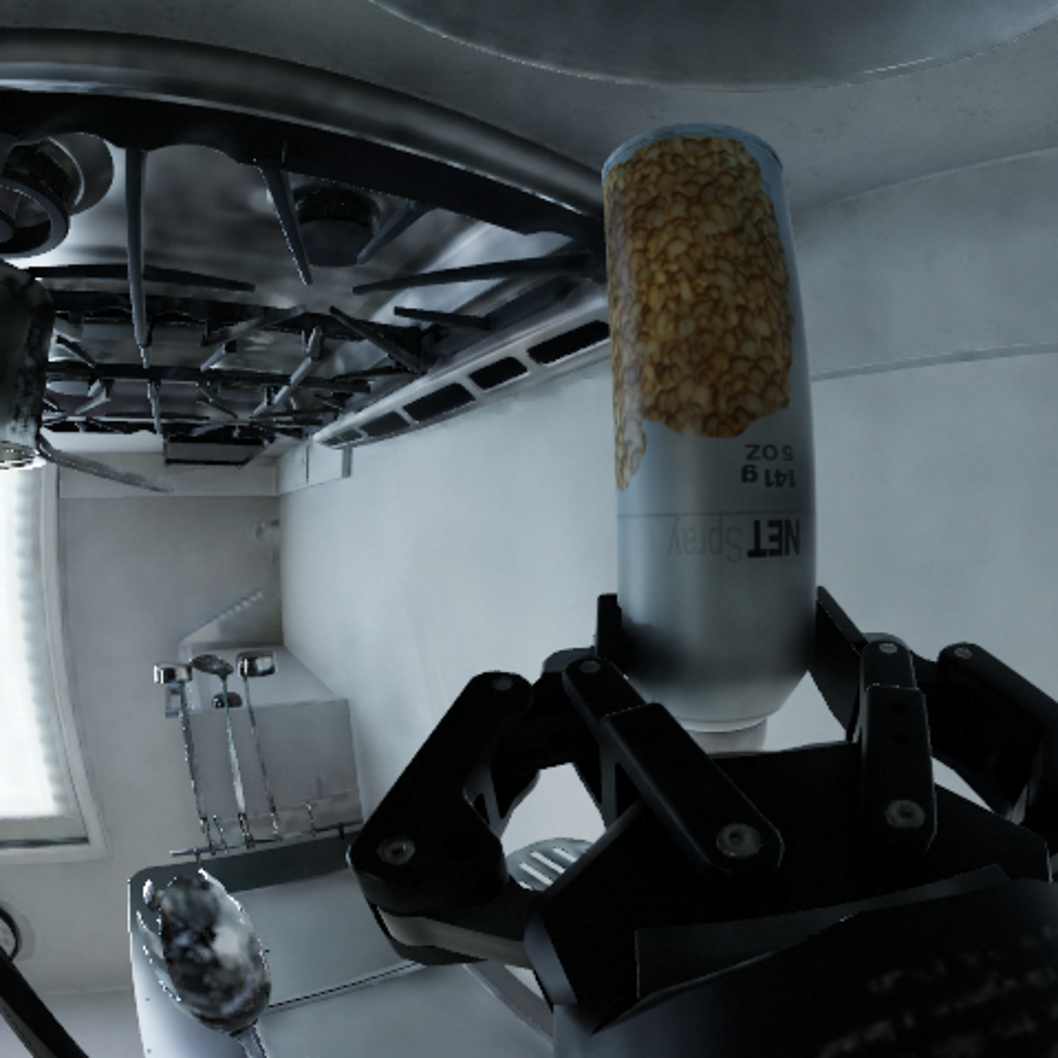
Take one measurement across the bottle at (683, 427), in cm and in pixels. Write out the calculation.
Real size: about 5.2 cm
Endpoints: (613, 430), (812, 423)
Size in the image = sqrt((812 - 613)^2 + (430 - 423)^2) = 199 px
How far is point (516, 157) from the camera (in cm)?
23.0
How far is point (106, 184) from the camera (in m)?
0.221
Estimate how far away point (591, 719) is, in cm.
10.4
